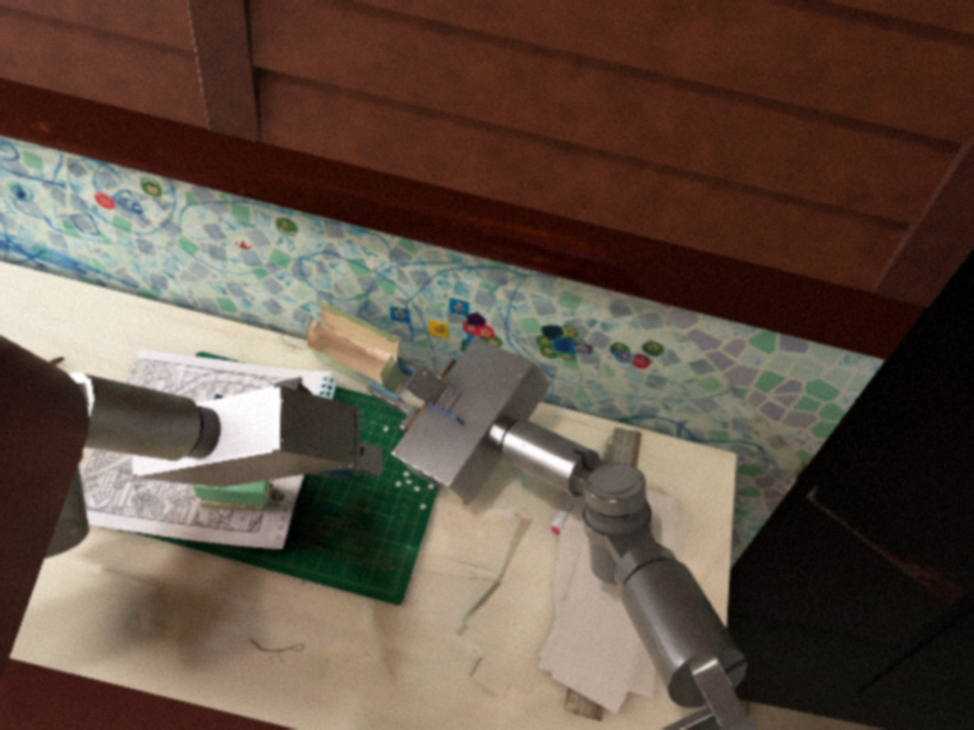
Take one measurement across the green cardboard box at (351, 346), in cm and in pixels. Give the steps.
Actual size ≈ 11.1 cm
Opposite edges: (306, 324), (401, 371)
Size in pixels = sqrt((401 - 306)^2 + (371 - 324)^2) = 106 px
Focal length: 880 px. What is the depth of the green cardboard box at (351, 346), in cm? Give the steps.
Depth = focal length * actual size / size in pixels = 880 * 11.1 / 106 = 92.2 cm
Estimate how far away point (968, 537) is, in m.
1.038
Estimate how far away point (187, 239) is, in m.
0.934
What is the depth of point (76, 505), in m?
0.457
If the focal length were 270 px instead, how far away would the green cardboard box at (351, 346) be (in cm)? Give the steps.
Depth = focal length * actual size / size in pixels = 270 * 11.1 / 106 = 28.3 cm
